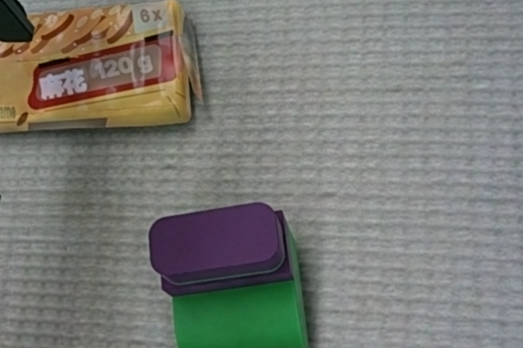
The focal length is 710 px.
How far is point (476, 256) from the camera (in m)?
0.369
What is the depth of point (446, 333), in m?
0.362
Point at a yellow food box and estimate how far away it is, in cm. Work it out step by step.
Location: (89, 71)
Opposite edges: (69, 10), (80, 127)
Size in the image = sqrt((80 - 69)^2 + (127 - 10)^2) = 118 px
Real size ≈ 7.5 cm
Depth = focal length * real size / size in the image = 710 * 7.5 / 118 = 45.1 cm
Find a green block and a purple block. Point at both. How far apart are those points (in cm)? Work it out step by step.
Green block: pixel (242, 327), depth ≈ 34.9 cm
Purple block: pixel (181, 239), depth ≈ 32.5 cm
Offset across the image ≈ 5.2 cm
Depth offset = 34.9 - 32.5 = 2.4 cm
Distance = sqrt(offset across the image^2 + depth offset^2) = sqrt(5.2^2 + 2.4^2) = 5.7 cm
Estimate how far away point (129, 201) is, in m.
0.423
